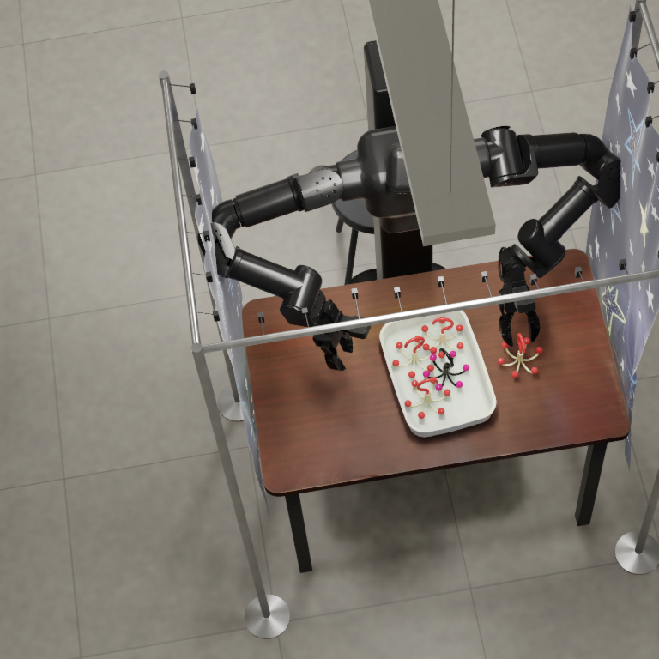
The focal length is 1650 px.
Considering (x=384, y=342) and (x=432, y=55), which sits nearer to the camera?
(x=432, y=55)

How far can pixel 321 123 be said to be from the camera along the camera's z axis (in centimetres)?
591.3

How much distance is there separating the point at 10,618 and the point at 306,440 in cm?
123.3

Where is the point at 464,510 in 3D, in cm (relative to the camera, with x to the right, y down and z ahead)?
(42.2, 56.7, 515.9)

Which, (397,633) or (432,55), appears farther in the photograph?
(397,633)

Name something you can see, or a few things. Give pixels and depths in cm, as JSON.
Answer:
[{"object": "black hook", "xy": [458, 385], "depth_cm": 449.6}]

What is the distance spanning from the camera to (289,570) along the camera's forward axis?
5095 mm

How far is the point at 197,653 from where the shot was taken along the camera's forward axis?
4.982 m

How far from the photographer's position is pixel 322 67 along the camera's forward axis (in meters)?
6.035

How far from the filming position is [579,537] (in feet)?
16.718

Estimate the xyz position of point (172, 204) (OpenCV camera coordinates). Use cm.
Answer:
(-55.1, -43.7, 577.8)

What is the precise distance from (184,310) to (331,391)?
1.150 meters

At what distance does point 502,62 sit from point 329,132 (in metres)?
0.691

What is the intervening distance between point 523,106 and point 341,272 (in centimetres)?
93.5

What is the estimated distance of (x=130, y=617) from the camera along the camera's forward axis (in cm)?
504.9

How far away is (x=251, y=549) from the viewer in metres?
4.516

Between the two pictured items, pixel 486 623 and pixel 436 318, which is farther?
pixel 486 623

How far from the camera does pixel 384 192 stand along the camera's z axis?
405.2cm
